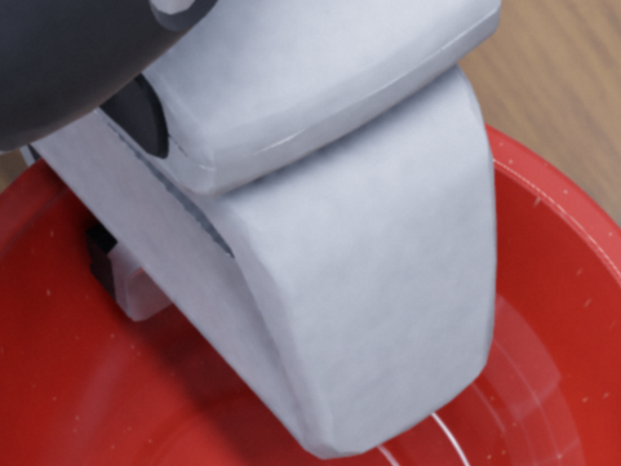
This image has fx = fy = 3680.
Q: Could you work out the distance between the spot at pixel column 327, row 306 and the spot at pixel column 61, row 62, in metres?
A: 0.13 m
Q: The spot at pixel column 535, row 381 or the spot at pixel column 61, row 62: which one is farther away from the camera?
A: the spot at pixel column 535, row 381
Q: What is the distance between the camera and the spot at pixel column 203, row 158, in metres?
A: 0.60 m
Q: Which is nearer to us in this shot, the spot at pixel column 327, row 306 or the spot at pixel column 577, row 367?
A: the spot at pixel column 327, row 306
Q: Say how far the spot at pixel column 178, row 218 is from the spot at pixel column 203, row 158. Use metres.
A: 0.07 m
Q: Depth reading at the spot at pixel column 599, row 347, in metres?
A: 0.75 m
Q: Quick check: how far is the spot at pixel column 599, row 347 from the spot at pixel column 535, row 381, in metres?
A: 0.02 m
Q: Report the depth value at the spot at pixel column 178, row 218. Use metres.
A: 0.66 m
